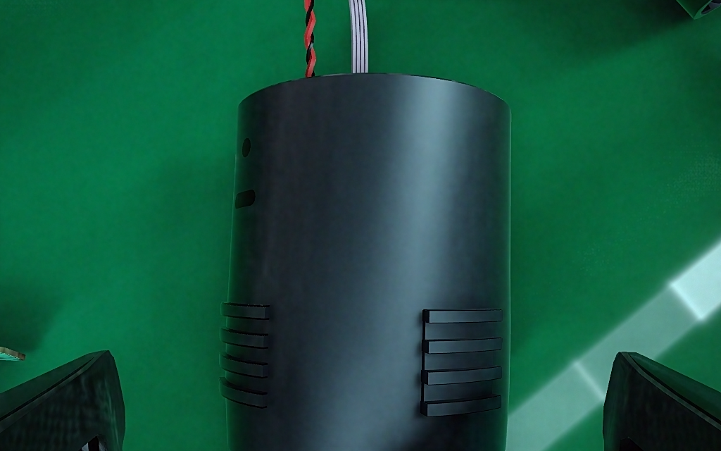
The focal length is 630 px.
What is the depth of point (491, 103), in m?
0.11
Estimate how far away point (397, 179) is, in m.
0.10
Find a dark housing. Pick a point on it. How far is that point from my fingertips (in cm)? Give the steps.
Where the fingertips would meet: at (359, 392), depth ≈ 9.2 cm
Dark housing: at (407, 230), depth ≈ 10.2 cm
Ahead = object depth − fingertip depth = 10.2 − 9.2 = 1.0 cm
Right of the fingertips ≈ 0.8 cm
Down from the fingertips ≈ -2.3 cm
Total distance = √(ahead² + right² + down²) = √(1.0² + 0.8² + (-2.3)²) = 2.6 cm
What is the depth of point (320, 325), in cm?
10.0
